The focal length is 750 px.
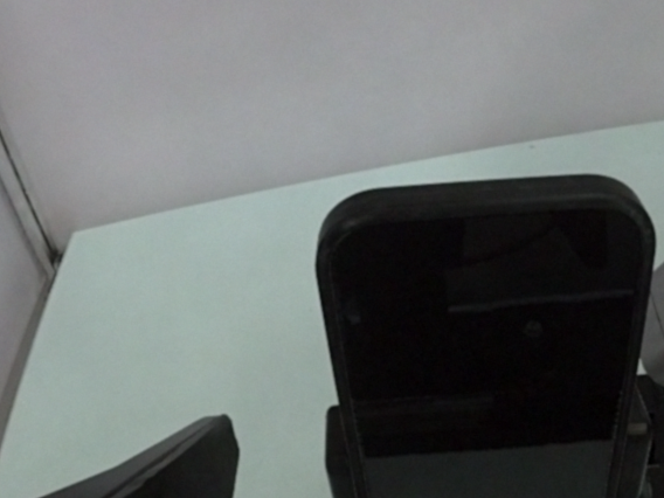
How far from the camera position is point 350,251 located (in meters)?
0.159

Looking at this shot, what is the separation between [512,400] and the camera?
7.12 inches

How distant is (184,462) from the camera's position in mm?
124

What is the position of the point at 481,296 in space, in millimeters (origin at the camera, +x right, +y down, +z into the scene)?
(33, 10, 164)

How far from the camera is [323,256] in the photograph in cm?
15.9

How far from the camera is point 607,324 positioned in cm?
16.7

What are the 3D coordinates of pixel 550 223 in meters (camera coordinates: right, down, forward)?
(0.046, -0.006, 0.153)

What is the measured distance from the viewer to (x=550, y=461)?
0.632ft

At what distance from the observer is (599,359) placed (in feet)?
0.566

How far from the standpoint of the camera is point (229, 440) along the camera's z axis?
0.149 metres
